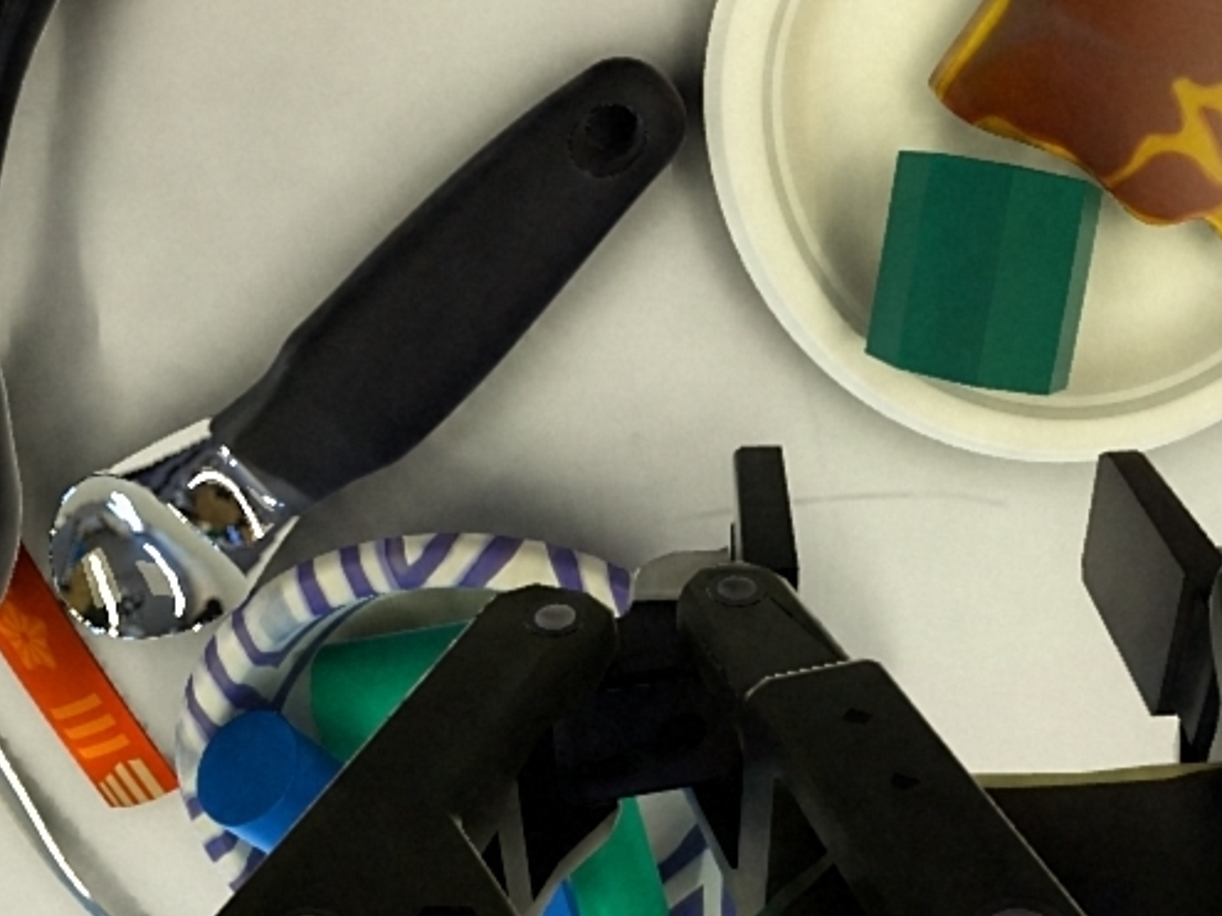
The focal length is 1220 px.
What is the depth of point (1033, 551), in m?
0.28
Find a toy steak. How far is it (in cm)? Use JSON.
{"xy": [1139, 90], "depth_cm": 22.3}
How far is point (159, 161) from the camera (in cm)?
24.5
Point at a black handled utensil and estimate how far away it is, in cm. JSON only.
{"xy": [329, 416], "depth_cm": 23.7}
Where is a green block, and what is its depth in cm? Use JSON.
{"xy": [1005, 280], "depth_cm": 20.7}
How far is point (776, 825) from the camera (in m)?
0.10
